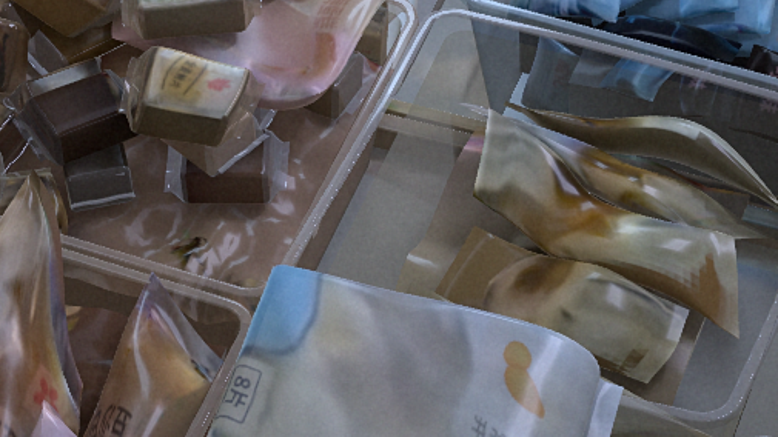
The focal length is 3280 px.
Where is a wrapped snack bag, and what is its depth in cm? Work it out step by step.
Pixel: (698, 256)
Edge pixels: (480, 161), (737, 297)
Span in the image = √((737 − 480)² + (297 − 161)²) = 291 px
Real span ≈ 20.0 cm
Distance from the camera = focal length × real span ÷ span in the image = 3280 × 20.0 ÷ 291 = 225.4 cm
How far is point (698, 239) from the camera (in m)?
2.199
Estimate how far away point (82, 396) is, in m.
2.101
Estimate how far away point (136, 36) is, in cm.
227.2
